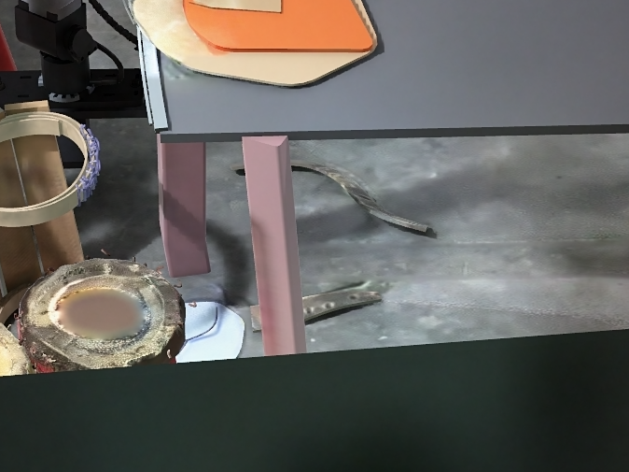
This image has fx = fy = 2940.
Input: Which is closer: the point at [127, 73], the cream rounded sheet at [160, 23]?
Output: The cream rounded sheet at [160, 23]
Input: please estimate depth for the point at [119, 83]
No need to be exact.
Output: 3.8 meters
Input: Is distance camera to the point at [592, 9] smaller than 5 meters? Answer yes or no.
Output: Yes
